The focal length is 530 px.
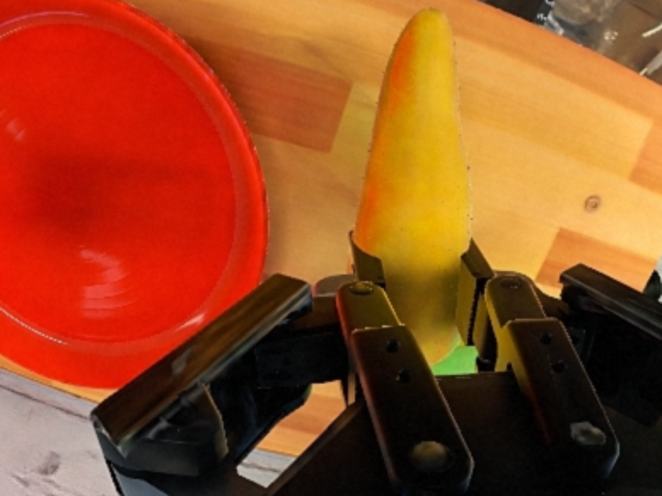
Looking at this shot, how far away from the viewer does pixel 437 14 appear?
0.134 meters

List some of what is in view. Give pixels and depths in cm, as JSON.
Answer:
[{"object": "red plate", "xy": [137, 207], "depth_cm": 21.3}]

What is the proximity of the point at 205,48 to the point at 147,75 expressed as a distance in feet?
0.083

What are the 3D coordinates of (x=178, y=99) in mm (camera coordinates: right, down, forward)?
(-60, -57, 196)

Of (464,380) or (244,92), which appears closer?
(464,380)

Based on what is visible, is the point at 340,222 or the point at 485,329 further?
the point at 340,222

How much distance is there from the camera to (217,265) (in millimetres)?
227

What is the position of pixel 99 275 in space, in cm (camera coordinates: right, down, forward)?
(-10.6, 1.3, 22.9)

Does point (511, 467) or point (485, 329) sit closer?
point (511, 467)

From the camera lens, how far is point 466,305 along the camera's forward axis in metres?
0.142

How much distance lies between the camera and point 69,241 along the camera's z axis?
0.721ft

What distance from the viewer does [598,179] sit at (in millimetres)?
214

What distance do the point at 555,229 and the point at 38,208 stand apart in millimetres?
231

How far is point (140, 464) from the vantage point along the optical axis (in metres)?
0.080

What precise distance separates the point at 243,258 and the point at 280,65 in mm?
81

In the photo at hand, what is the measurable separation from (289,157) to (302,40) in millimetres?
47

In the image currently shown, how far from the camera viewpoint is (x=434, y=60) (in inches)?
5.30

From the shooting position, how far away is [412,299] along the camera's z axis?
5.76 inches
